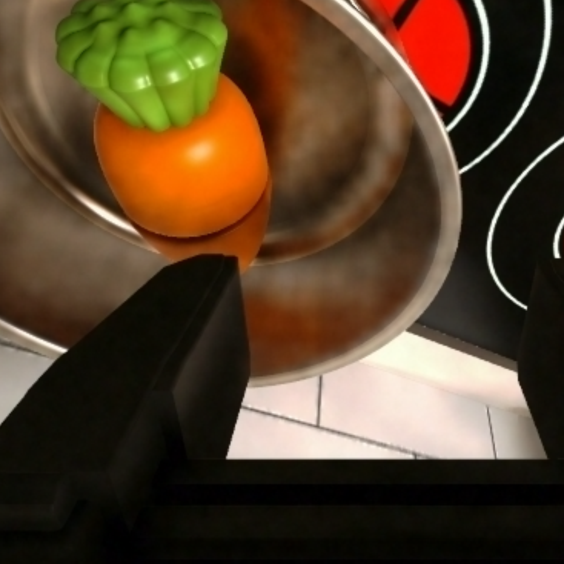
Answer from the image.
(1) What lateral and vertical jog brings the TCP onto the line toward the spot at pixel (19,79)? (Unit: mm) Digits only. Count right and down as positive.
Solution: [-92, -30]
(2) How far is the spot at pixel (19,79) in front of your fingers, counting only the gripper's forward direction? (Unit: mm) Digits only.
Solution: 61
